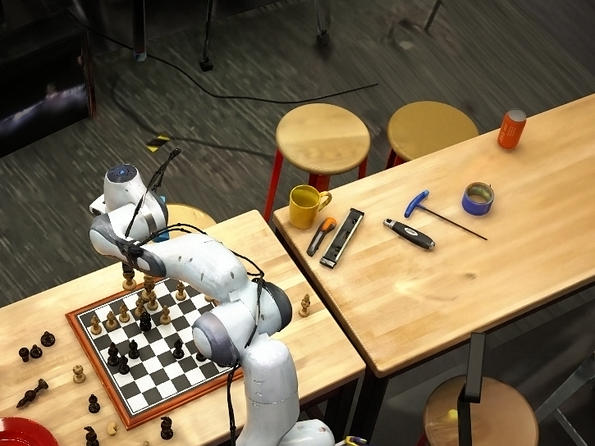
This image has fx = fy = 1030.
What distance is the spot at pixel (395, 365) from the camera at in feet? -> 8.8 ft
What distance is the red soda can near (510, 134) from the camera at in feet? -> 10.4 ft
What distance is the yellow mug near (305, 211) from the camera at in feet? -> 9.4 ft
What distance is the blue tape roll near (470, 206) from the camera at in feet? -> 9.9 ft
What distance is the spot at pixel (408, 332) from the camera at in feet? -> 9.0 ft
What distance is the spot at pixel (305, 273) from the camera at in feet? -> 9.7 ft
